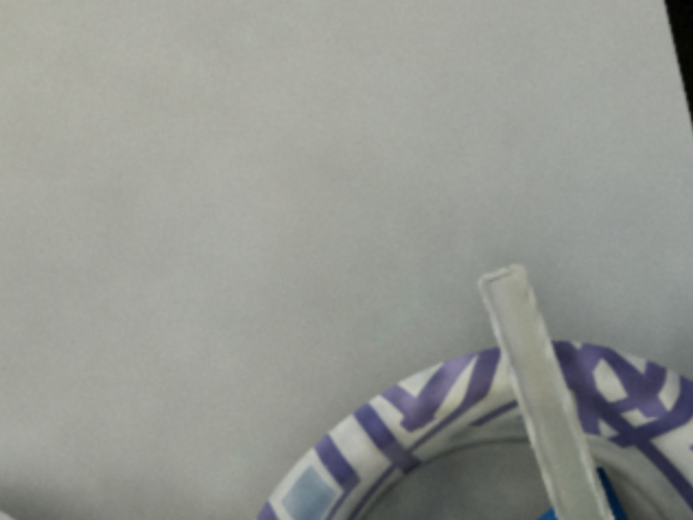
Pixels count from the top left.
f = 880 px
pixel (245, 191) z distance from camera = 0.23 m.
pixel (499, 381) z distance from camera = 0.19 m.
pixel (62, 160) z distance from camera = 0.23 m.
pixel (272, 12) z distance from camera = 0.23 m.
